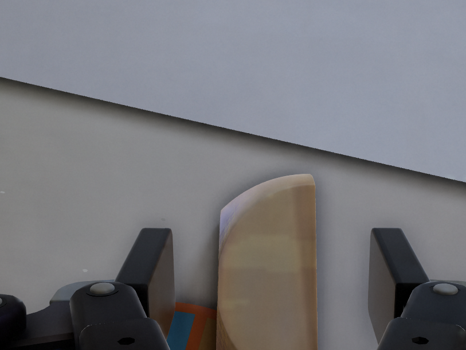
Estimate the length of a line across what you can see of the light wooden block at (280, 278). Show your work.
Physical size ≈ 2.4 cm
Opposite edges: (217, 278), (316, 278)
Size in pixels = 316 - 217 = 99 px
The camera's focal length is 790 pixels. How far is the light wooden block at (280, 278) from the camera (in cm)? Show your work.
Depth = focal length × physical size / size in pixels = 790 × 2.4 / 99 = 19.2 cm
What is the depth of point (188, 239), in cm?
21.9
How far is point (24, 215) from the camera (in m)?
0.221
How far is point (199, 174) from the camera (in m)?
0.226
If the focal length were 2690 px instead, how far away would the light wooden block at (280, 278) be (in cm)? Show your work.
Depth = focal length × physical size / size in pixels = 2690 × 2.4 / 99 = 65.2 cm
